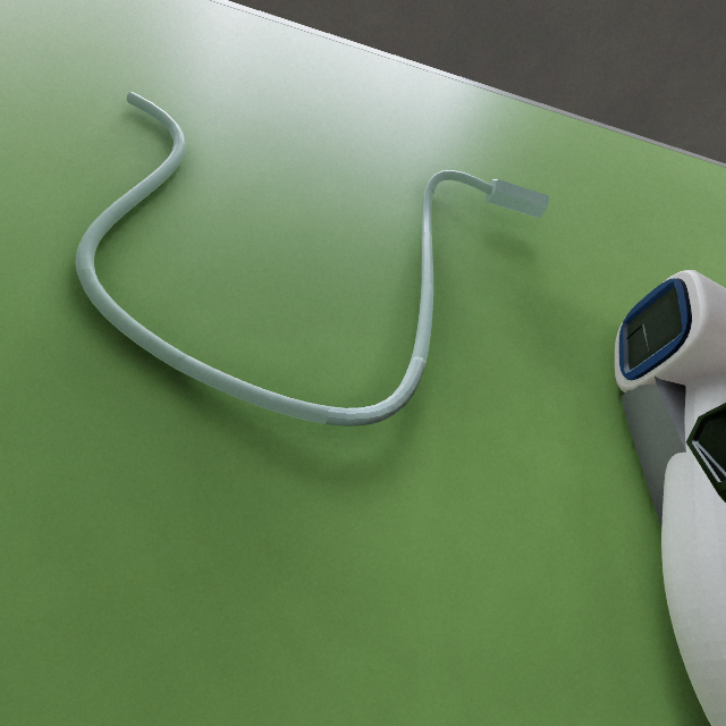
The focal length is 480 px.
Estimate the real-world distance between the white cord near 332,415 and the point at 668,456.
9.4 cm
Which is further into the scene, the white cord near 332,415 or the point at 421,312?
the point at 421,312
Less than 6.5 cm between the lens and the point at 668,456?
nope
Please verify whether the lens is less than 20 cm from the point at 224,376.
yep
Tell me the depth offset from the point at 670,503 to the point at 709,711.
-2.7 cm
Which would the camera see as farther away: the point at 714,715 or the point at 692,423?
the point at 692,423
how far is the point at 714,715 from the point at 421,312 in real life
10.8 cm
